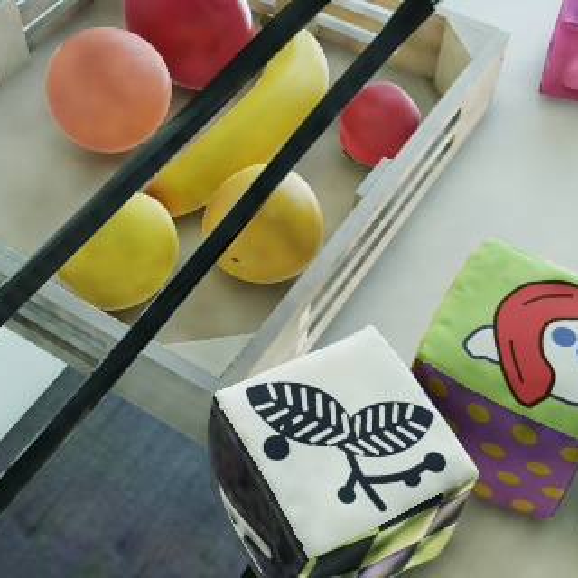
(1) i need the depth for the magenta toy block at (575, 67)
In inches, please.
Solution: 22.6 in
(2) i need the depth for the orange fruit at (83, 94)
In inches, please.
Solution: 20.0 in
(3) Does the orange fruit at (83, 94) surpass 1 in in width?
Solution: yes
